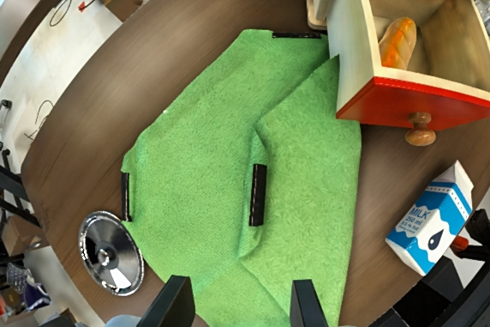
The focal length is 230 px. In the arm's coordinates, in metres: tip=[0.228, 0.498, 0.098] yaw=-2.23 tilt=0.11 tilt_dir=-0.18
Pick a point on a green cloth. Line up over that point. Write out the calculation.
Green cloth: pixel (266, 130)
Spot straight below the gripper: (257, 235)
Error right in the picture ≈ 0.008 m
Error up in the picture ≈ 0.086 m
Picture right, in the arm's axes = (cos(yaw), sin(yaw)) = (cos(-2.23), sin(-2.23)) = (-0.612, -0.790)
Picture up, in the arm's axes = (-sin(yaw), cos(yaw)) = (0.790, -0.612)
Move = error right × picture right + error up × picture up = 0.008 × (-0.612, -0.790) + 0.086 × (0.790, -0.612) = (0.063, -0.059) m
Target = tip + move = (0.228, 0.498) + (0.063, -0.059) = (0.291, 0.439) m
Length of the move = √(0.063² + (-0.059)²) = 0.086 m
Lined up before moving (within 0.02 m)? 0.086 ≥ 0.02, so no
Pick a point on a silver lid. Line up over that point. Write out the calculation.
Silver lid: pixel (107, 248)
Spot straight below the gripper: (257, 235)
Error right in the picture ≈ -0.163 m
Error up in the picture ≈ -0.031 m
Picture right, in the arm's axes = (cos(yaw), sin(yaw)) = (cos(-2.23), sin(-2.23)) = (-0.612, -0.790)
Picture up, in the arm's axes = (-sin(yaw), cos(yaw)) = (0.790, -0.612)
Move = error right × picture right + error up × picture up = -0.163 × (-0.612, -0.790) + (-0.031) × (0.790, -0.612) = (0.075, 0.148) m
Target = tip + move = (0.228, 0.498) + (0.075, 0.148) = (0.303, 0.646) m
Length of the move = √(0.075² + 0.148²) = 0.166 m
Lined up before moving (within 0.02 m)? 0.166 ≥ 0.02, so no
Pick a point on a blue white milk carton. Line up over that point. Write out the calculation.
Blue white milk carton: pixel (421, 225)
Spot straight below the gripper: (257, 235)
Error right in the picture ≈ 0.136 m
Error up in the picture ≈ 0.006 m
Picture right, in the arm's axes = (cos(yaw), sin(yaw)) = (cos(-2.23), sin(-2.23)) = (-0.612, -0.790)
Picture up, in the arm's axes = (-sin(yaw), cos(yaw)) = (0.790, -0.612)
Move = error right × picture right + error up × picture up = 0.136 × (-0.612, -0.790) + 0.006 × (0.790, -0.612) = (-0.078, -0.111) m
Target = tip + move = (0.228, 0.498) + (-0.078, -0.111) = (0.150, 0.387) m
Length of the move = √((-0.078)² + (-0.111)²) = 0.136 m
Lined up before moving (within 0.02 m)? 0.136 ≥ 0.02, so no
